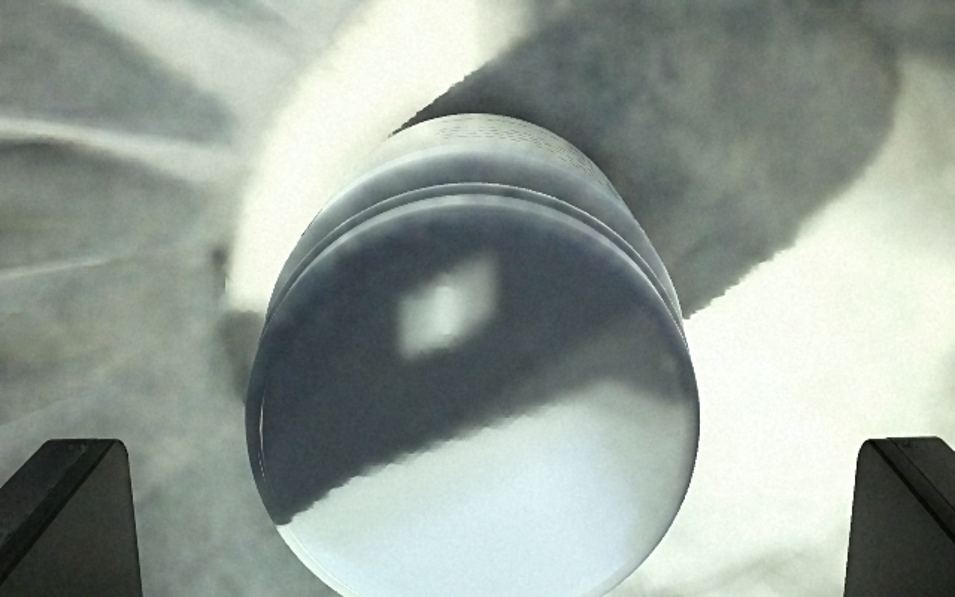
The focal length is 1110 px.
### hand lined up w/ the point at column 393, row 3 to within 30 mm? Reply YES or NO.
NO

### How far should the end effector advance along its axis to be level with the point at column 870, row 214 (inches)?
2.4 in

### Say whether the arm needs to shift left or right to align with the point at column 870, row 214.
right

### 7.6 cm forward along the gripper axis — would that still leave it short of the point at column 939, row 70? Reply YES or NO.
NO

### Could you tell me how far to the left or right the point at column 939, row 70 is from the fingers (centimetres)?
6.1 cm to the right

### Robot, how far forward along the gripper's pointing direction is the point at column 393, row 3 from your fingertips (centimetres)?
6.0 cm

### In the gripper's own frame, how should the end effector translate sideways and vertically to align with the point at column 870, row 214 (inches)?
2.2 in to the right / 0.7 in up

